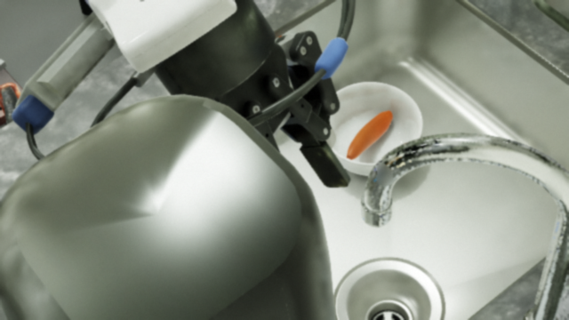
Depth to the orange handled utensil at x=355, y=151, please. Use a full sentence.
The estimated depth of the orange handled utensil at x=355, y=151 from the camera is 1159mm.

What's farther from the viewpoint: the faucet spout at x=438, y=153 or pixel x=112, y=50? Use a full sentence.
Of the faucet spout at x=438, y=153 and pixel x=112, y=50, the one with the larger depth is pixel x=112, y=50.

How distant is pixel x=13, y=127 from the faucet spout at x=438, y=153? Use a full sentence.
The vector from the faucet spout at x=438, y=153 to pixel x=13, y=127 has a length of 568mm.

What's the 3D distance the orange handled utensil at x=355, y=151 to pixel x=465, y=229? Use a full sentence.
Measured in 3D, the distance from the orange handled utensil at x=355, y=151 to pixel x=465, y=229 is 149mm.

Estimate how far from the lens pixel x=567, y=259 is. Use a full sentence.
From the lens, pixel x=567, y=259 is about 739mm away.

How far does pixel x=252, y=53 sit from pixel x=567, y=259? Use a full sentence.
Measured point to point, pixel x=567, y=259 and pixel x=252, y=53 are 285mm apart.

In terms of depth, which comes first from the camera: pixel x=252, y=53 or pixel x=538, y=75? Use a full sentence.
From the camera's viewpoint, the closer of pixel x=252, y=53 and pixel x=538, y=75 is pixel x=252, y=53.

